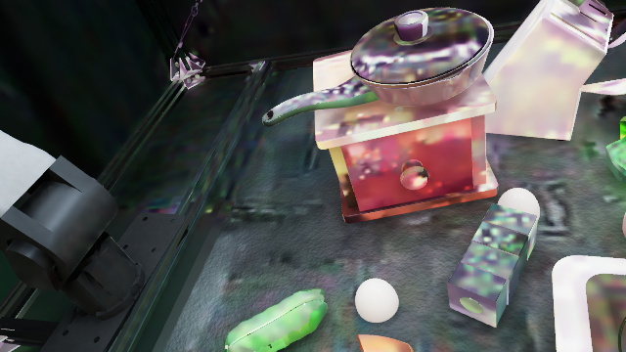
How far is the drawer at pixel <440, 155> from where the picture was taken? 40.0 centimetres
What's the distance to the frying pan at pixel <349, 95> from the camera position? 37.8 centimetres
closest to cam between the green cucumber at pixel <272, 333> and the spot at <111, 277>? the green cucumber at pixel <272, 333>
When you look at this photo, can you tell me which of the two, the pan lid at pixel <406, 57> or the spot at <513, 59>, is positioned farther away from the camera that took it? the spot at <513, 59>
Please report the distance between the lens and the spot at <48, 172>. 35.5 centimetres
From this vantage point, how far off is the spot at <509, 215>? 36.6 centimetres
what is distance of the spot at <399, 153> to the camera 39.6 centimetres
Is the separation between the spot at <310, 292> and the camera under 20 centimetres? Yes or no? no
